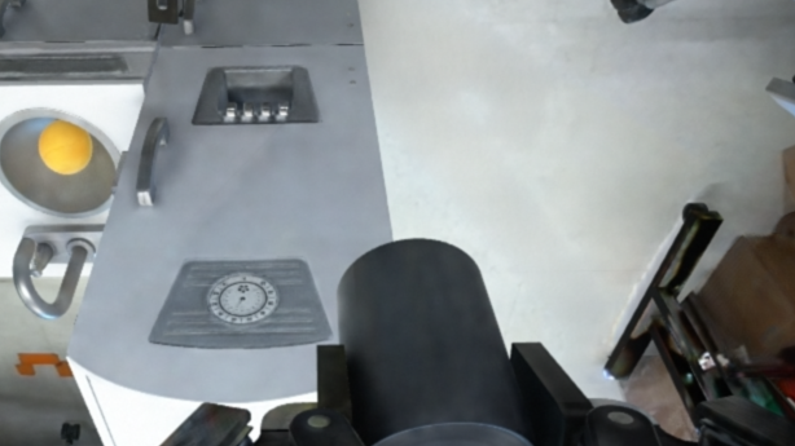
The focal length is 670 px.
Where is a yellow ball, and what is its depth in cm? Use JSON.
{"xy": [66, 141], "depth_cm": 82.0}
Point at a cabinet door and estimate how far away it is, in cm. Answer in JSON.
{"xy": [57, 12], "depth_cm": 89.4}
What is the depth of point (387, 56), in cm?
119.6
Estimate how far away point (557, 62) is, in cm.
120.7
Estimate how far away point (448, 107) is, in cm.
127.2
